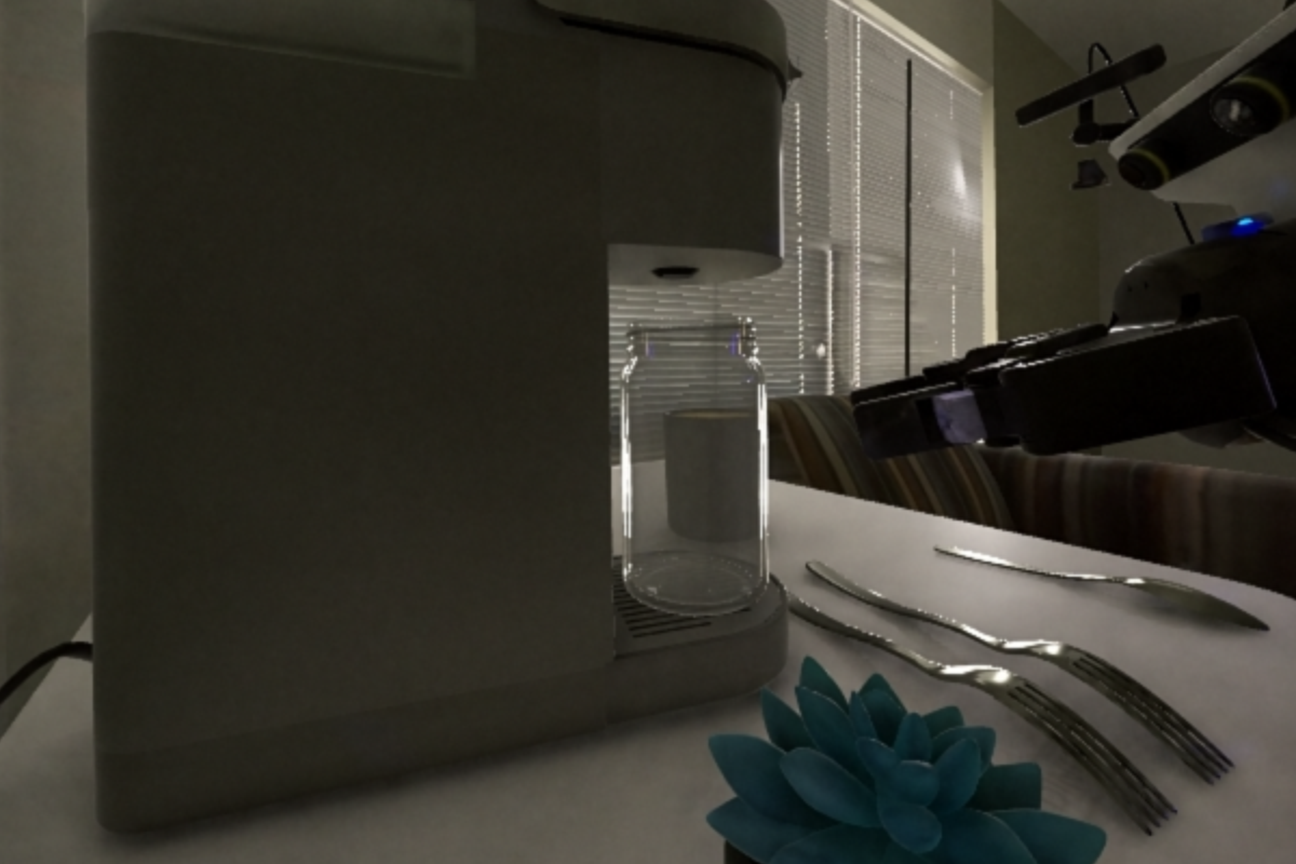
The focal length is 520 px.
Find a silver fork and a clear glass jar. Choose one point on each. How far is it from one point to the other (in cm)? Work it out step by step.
Silver fork: at (1011, 698), depth ≈ 19.5 cm
Clear glass jar: at (698, 562), depth ≈ 23.3 cm
Offset in the image plane ≈ 11.9 cm
Depth offset = 23.3 − 19.5 = 3.8 cm
Straight-line distance = √(offset in the image plane² + depth offset²) = √(11.9² + 3.8²) = 12.5 cm
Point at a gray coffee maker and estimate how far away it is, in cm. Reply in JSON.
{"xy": [433, 424], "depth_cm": 18.6}
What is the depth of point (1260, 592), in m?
0.319
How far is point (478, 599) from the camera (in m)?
0.190
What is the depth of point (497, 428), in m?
0.193
